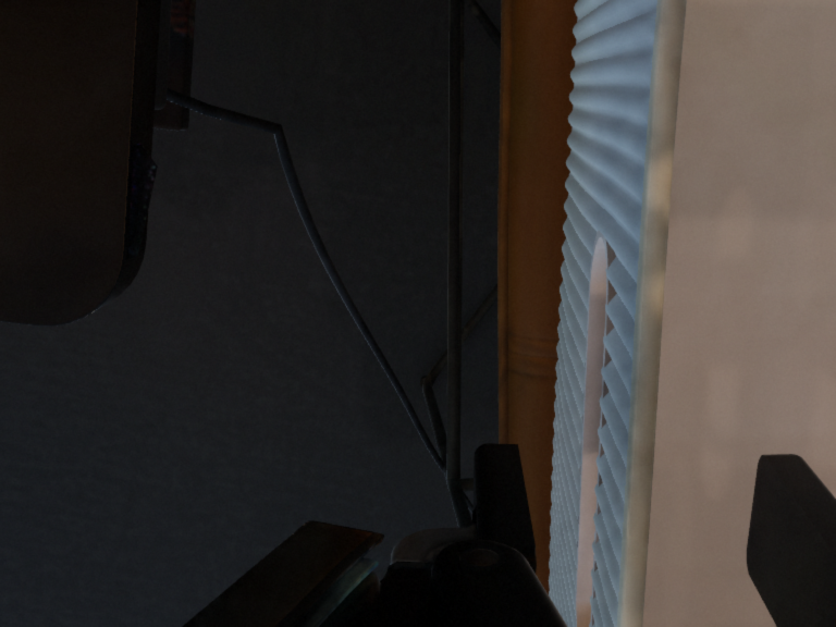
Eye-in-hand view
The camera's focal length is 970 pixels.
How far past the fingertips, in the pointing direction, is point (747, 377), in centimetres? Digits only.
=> 14.9
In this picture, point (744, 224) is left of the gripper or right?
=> right
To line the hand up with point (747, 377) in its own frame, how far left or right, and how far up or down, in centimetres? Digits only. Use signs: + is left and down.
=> (-6.3, 3.0)
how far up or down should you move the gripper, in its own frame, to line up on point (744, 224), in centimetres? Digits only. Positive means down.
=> -2.0
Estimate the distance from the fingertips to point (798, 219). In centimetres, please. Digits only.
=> 17.0
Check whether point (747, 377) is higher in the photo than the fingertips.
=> yes
